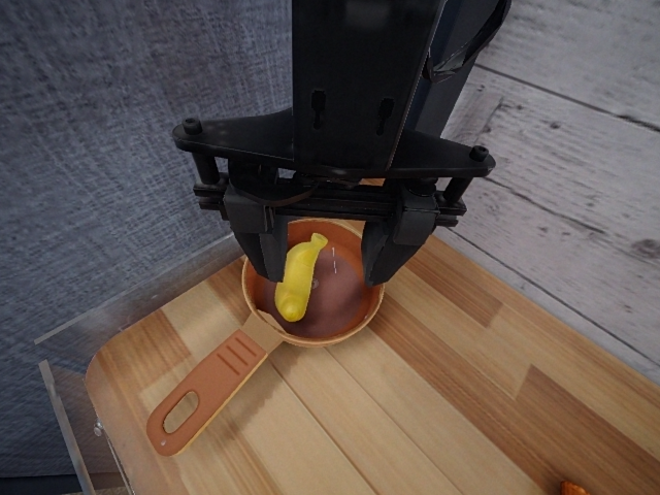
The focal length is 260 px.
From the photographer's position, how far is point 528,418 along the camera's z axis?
14.8 cm

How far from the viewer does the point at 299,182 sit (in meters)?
0.080

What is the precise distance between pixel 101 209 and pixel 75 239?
2.1 cm

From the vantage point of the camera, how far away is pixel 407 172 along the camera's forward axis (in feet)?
0.252

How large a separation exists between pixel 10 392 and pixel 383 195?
25.1 cm

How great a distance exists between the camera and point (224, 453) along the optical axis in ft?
0.415

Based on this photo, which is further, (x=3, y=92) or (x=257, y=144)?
(x=3, y=92)

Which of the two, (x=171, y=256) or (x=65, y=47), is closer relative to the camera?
(x=65, y=47)

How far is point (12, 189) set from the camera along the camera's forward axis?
0.112 m

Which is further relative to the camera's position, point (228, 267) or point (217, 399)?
point (228, 267)

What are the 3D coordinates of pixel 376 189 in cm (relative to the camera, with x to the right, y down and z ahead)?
(1.8, -2.2, 9.7)

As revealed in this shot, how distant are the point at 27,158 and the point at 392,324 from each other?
0.204 metres

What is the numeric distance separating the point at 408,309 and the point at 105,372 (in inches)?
7.31

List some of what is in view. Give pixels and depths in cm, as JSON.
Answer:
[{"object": "yellow banana", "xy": [290, 292], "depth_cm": 15.5}]

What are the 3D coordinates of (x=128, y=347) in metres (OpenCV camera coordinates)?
(-0.118, 0.058, 0.152)

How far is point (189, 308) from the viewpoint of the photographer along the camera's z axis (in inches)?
6.63

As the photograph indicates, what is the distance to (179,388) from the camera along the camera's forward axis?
11.7 cm

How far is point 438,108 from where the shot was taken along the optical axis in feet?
0.494
